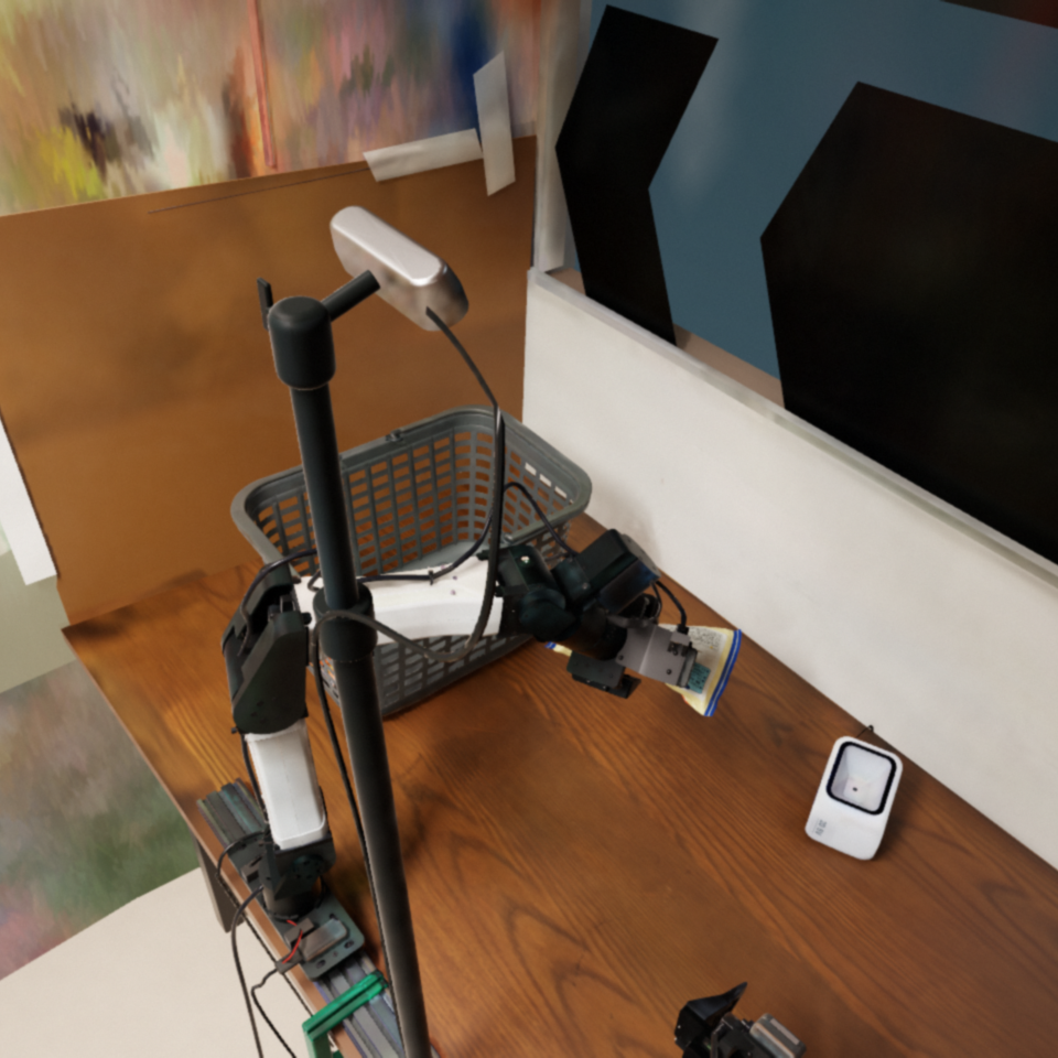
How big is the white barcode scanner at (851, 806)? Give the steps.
Real span ~ 14.1 cm
Endpoints: (837, 850), (872, 745)
Span in pixels = sqrt((872 - 837)**2 + (850 - 745)**2) = 111 px
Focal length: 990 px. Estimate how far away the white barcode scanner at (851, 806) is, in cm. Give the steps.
Depth = focal length * real span / span in pixels = 990 * 14.1 / 111 = 125.8 cm
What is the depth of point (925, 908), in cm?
120.1
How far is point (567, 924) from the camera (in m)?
1.162
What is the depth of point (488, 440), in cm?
177.8
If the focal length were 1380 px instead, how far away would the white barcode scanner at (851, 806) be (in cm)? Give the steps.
Depth = focal length * real span / span in pixels = 1380 * 14.1 / 111 = 175.3 cm
